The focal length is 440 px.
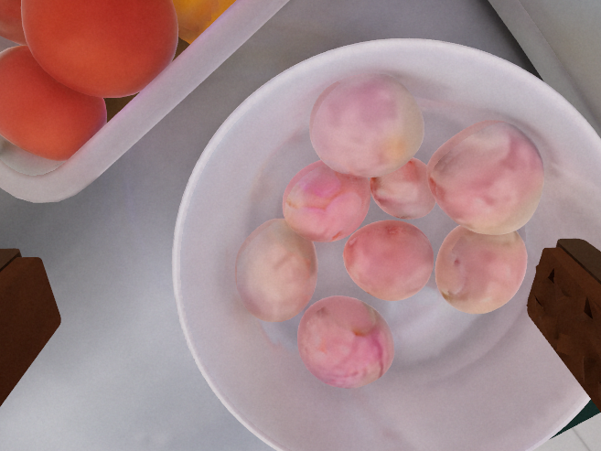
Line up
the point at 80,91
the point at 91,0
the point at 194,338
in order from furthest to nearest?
the point at 194,338, the point at 80,91, the point at 91,0

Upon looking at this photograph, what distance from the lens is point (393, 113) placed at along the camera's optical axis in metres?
0.182

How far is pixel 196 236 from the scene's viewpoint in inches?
7.85

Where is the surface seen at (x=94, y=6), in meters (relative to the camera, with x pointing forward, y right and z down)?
(0.150, -0.070, -0.075)

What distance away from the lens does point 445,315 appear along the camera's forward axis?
0.828 ft

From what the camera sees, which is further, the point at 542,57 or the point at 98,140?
the point at 542,57

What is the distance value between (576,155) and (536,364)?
98mm

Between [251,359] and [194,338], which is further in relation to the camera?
[251,359]

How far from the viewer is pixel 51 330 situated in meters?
0.066

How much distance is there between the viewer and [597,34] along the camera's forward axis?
0.199m

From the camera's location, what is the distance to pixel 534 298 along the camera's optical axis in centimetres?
6.5

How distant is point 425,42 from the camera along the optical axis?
0.163 m

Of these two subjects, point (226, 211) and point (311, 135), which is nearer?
point (311, 135)

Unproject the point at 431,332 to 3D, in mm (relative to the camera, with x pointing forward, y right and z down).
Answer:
(255, 77, 63)

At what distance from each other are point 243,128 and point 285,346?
5.16 inches

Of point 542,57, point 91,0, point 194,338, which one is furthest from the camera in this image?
point 542,57

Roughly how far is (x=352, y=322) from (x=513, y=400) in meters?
0.081

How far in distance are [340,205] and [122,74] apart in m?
0.105

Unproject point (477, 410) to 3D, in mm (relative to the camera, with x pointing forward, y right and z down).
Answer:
(209, 85, 89)

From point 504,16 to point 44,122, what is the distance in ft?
0.730

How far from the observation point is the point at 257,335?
240 mm

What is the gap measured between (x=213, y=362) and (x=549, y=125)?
176mm

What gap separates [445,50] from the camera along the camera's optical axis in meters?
0.163
